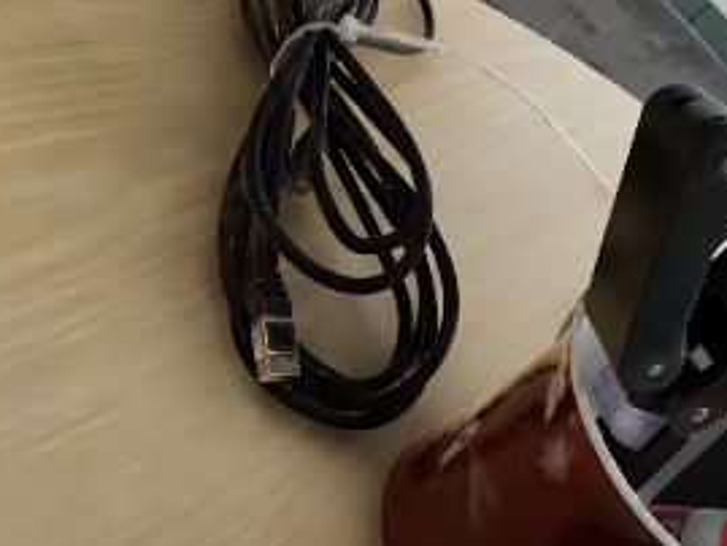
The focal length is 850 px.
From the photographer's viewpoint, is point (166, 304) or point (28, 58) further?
point (28, 58)

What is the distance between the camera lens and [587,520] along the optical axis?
0.202 meters

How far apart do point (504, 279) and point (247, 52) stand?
148mm

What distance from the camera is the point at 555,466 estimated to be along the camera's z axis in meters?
0.209

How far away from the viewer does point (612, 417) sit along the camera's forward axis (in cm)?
20.0

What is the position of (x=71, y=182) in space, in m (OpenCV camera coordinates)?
(-0.096, -0.029, 0.282)

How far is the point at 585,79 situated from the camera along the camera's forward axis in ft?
1.788

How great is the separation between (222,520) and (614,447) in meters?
0.109

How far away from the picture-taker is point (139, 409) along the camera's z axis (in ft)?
0.802

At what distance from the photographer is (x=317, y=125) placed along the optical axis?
30.9cm

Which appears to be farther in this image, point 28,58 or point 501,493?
point 28,58

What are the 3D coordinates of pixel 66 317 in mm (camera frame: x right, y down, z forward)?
(-88, 13, 251)

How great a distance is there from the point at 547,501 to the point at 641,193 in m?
0.082

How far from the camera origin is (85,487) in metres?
0.222

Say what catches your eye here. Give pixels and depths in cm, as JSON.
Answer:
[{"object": "black coiled cable", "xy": [301, 55], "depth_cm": 32.6}]

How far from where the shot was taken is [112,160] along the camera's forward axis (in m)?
0.298

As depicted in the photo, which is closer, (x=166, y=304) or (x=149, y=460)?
(x=149, y=460)

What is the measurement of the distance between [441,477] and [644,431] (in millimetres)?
67
